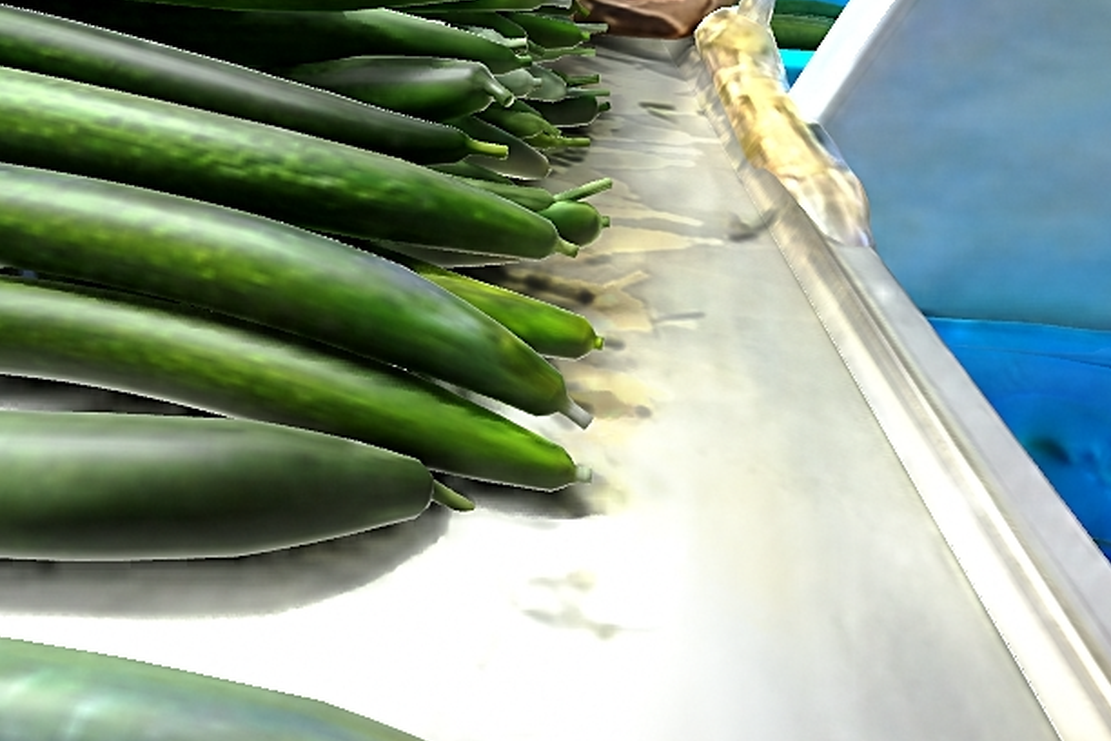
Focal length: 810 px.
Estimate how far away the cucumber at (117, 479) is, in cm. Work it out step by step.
Real span ~ 3.6 cm
Opposite edges: (112, 560), (122, 414)
Span in pixels = sqrt((122 - 112)**2 + (560 - 414)**2) = 146 px
Depth = focal length * real span / span in pixels = 810 * 3.6 / 146 = 20.0 cm
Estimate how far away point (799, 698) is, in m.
0.201
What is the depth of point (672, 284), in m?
0.352
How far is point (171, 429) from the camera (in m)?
0.207
